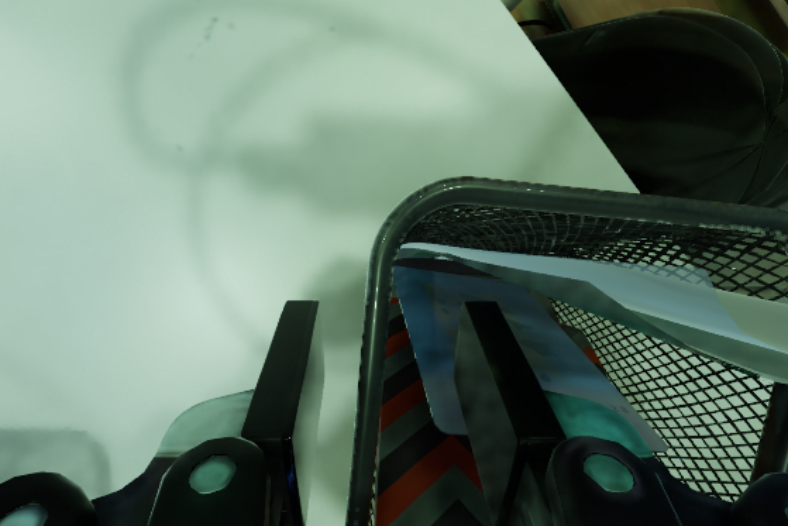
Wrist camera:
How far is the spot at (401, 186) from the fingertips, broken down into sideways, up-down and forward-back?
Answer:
Estimate: 0.010 m to the right, 0.005 m up and 0.109 m forward.
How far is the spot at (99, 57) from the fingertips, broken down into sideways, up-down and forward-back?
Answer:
Estimate: 0.113 m to the left, 0.055 m up and 0.117 m forward.
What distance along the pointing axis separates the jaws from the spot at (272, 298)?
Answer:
0.085 m along the approach axis.
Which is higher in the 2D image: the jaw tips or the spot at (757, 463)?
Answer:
The jaw tips are higher in the 2D image.
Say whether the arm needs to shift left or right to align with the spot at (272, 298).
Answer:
Left, that's it.
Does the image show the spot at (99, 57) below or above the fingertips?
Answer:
In the image, the spot at (99, 57) is above the fingertips.
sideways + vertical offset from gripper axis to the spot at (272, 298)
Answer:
The in-plane displacement from the gripper axis to the spot at (272, 298) amounts to 0.048 m to the left and 0.039 m down.
